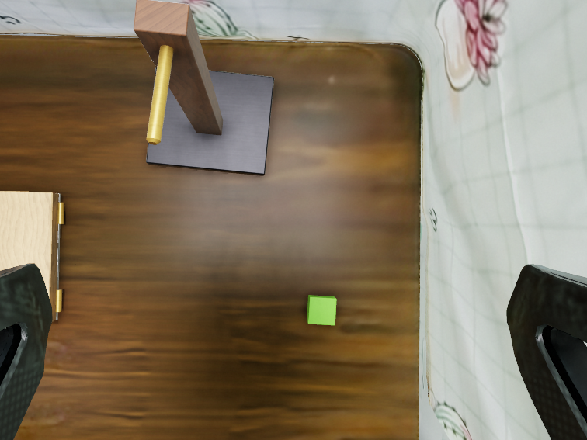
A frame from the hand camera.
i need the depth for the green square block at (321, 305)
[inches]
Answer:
14.8 in
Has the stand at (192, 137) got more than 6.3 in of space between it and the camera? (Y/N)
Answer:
Y
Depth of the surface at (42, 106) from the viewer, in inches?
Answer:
14.2 in
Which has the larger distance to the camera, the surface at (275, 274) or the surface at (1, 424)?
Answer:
the surface at (275, 274)
